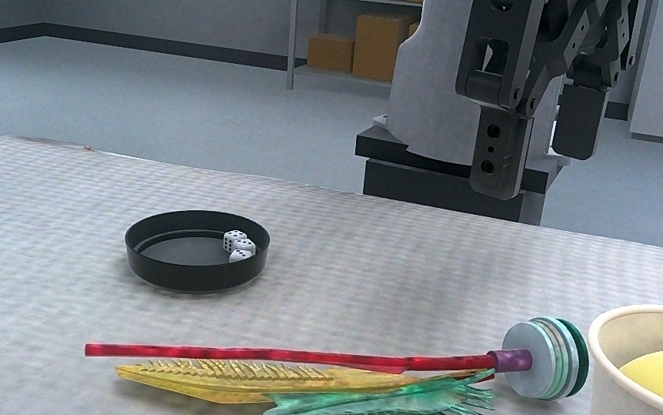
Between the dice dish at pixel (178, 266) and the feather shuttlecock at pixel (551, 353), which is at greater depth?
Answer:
dice dish
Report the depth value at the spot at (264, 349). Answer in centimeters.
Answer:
29.5
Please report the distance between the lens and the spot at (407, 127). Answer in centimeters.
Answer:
67.4
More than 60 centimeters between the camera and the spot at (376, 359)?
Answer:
nope
